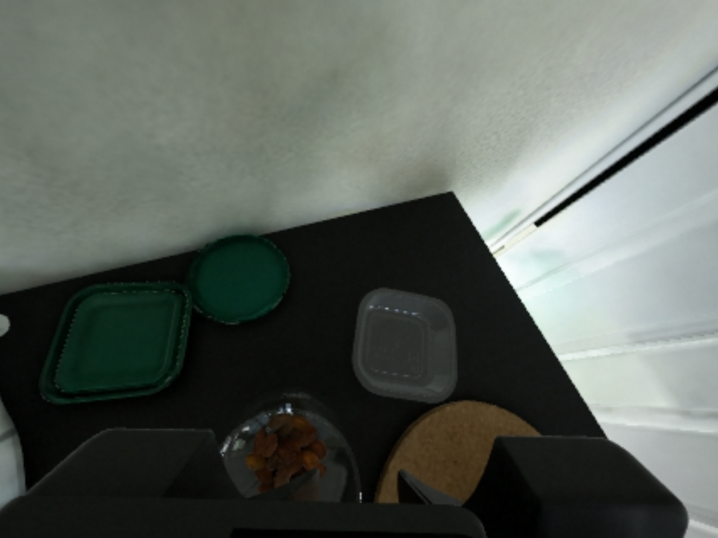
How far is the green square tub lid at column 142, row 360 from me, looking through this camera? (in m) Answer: ~0.216m.
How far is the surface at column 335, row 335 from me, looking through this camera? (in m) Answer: ~0.257m.
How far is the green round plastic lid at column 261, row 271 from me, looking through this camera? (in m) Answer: ~0.266m.
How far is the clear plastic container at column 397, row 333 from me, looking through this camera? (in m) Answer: ~0.267m.
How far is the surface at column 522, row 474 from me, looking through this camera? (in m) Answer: ~0.038m.
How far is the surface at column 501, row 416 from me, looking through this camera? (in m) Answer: ~0.246m.
